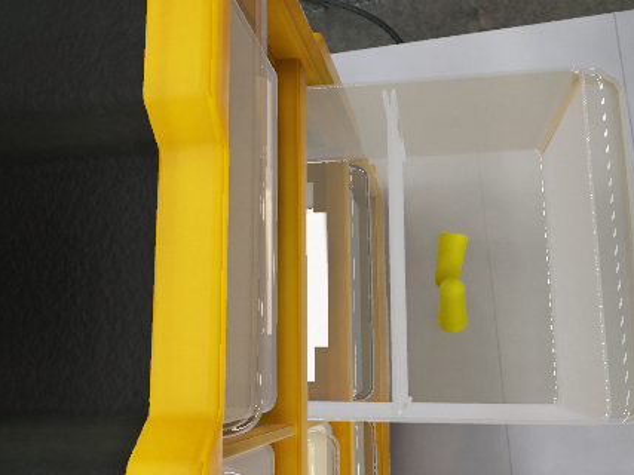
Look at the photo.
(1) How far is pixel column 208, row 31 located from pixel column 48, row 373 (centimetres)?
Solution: 7.2 centimetres
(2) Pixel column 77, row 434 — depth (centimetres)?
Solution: 12.3 centimetres
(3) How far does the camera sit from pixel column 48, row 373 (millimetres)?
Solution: 130 millimetres
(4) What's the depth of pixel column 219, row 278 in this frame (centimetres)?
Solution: 12.6 centimetres
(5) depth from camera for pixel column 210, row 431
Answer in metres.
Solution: 0.118 metres
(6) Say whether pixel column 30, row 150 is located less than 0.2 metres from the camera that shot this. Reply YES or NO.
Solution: YES
